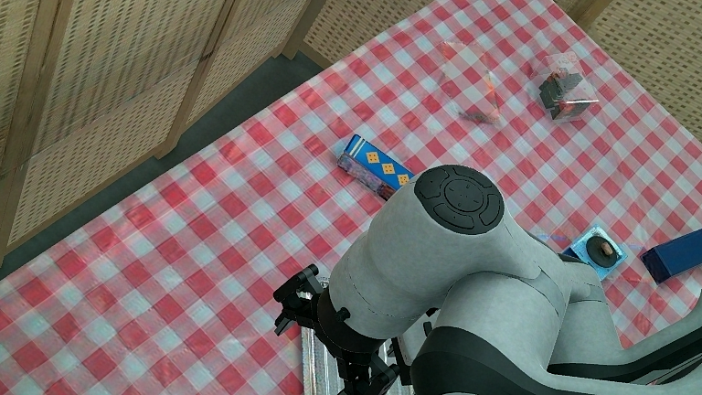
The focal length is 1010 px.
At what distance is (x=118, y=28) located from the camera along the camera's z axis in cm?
163.2

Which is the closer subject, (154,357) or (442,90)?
(154,357)

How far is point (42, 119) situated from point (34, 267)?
0.454 m

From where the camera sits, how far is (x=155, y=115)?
211.3cm

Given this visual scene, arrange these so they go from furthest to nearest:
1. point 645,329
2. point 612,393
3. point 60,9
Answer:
point 645,329 → point 60,9 → point 612,393

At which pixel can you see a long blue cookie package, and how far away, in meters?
(373,162), 1.553 meters

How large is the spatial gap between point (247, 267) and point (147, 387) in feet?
0.756

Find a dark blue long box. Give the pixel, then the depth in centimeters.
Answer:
(657,277), 171.2 centimeters

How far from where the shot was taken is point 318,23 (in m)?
2.568

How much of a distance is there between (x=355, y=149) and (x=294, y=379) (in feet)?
1.260

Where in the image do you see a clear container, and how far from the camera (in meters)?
[556,71], 1.810 meters

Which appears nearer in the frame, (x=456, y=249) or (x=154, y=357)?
(x=456, y=249)

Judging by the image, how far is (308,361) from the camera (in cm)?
135.1

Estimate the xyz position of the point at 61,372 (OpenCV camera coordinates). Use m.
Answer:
(-0.350, 0.212, 1.228)

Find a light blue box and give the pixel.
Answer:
(579, 250)

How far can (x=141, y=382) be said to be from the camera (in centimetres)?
126.1

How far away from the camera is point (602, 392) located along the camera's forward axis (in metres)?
0.742

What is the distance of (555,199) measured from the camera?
1.725m

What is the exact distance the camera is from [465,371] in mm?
750

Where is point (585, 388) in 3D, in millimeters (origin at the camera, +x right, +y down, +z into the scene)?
(173, 140, 746)

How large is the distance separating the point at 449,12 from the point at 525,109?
9.12 inches
